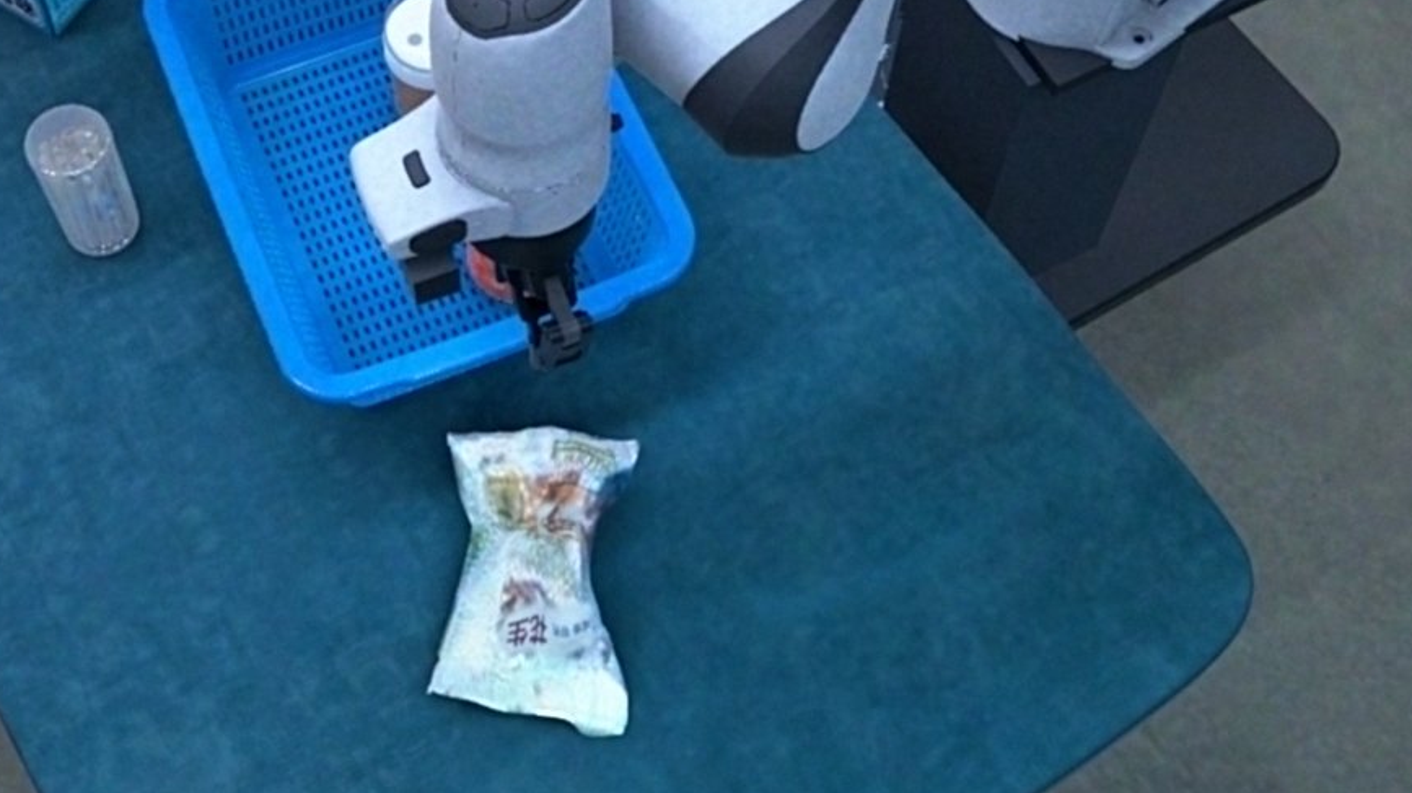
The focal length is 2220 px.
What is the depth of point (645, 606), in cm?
136.2
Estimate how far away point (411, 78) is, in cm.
147.9
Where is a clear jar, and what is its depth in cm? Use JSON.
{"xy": [96, 201], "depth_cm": 144.6}
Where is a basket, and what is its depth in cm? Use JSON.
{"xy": [289, 289], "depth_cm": 142.8}
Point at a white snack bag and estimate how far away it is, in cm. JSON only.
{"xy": [541, 578], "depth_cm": 130.5}
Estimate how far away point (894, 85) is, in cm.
175.4
